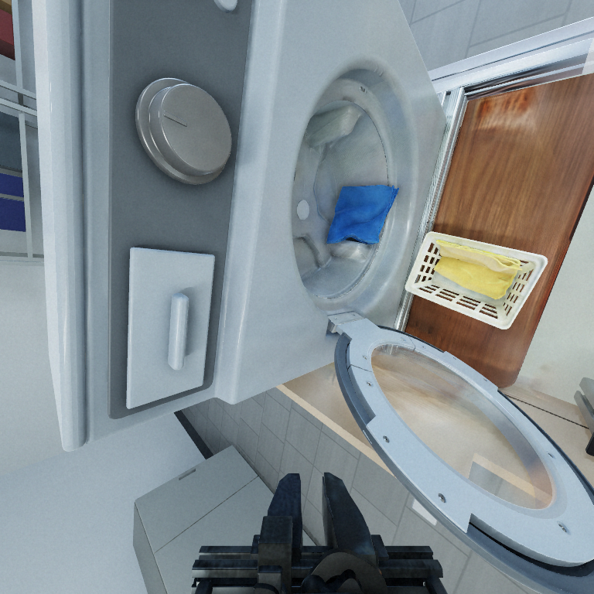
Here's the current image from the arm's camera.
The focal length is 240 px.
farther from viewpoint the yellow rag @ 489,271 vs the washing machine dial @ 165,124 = yellow rag
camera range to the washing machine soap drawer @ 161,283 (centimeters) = 14.5
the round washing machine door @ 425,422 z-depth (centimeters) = 19.9
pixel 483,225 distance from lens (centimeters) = 38.3
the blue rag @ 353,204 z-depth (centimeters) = 40.1
